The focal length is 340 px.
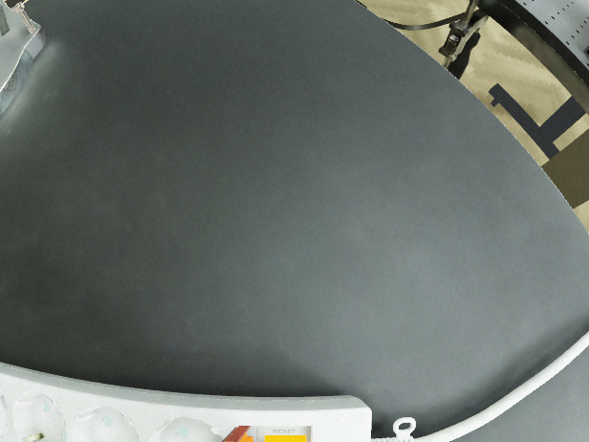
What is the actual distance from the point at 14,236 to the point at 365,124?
0.872 ft

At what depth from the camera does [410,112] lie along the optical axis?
235mm

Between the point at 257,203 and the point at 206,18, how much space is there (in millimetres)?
187

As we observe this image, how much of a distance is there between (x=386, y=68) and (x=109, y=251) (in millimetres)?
243

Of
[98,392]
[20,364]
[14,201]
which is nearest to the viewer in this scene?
[98,392]

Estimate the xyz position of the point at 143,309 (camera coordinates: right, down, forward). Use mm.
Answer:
(-88, 51, 181)

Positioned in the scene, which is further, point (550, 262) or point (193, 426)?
point (550, 262)

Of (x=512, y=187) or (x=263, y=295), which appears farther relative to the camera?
(x=512, y=187)

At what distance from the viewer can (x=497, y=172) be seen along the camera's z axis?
224mm

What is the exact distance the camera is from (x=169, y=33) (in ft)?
0.830

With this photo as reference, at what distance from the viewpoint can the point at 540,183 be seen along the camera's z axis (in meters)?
0.225

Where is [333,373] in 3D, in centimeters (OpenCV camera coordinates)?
(2.2, 8.4, 17.6)

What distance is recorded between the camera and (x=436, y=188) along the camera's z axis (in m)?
0.216

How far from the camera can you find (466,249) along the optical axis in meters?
0.204

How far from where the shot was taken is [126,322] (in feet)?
0.581

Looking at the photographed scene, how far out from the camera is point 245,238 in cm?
19.8

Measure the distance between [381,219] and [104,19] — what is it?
31.8 centimetres
